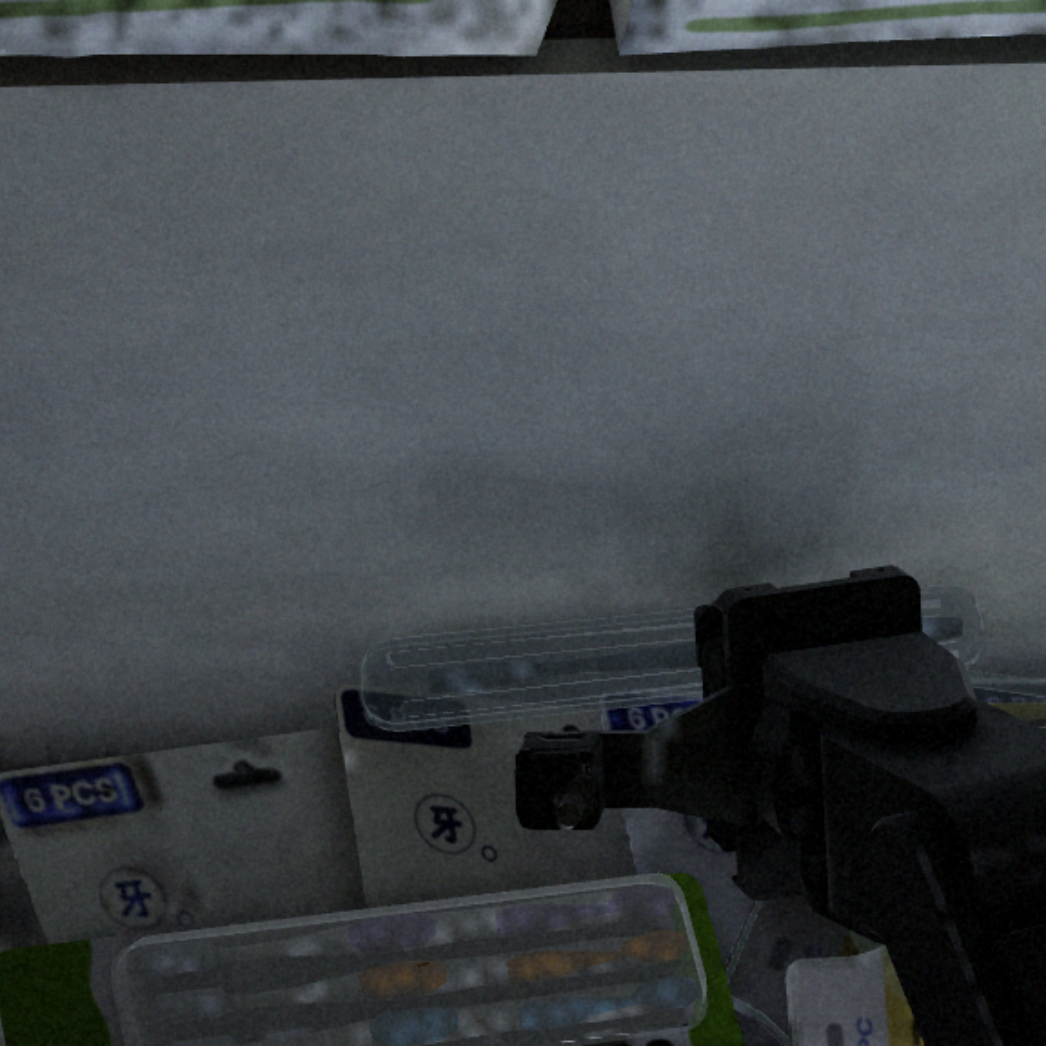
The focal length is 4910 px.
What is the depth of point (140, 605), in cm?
160.6
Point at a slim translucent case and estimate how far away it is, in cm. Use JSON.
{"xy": [631, 665], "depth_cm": 165.1}
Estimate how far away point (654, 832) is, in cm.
165.3
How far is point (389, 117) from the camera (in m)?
1.369
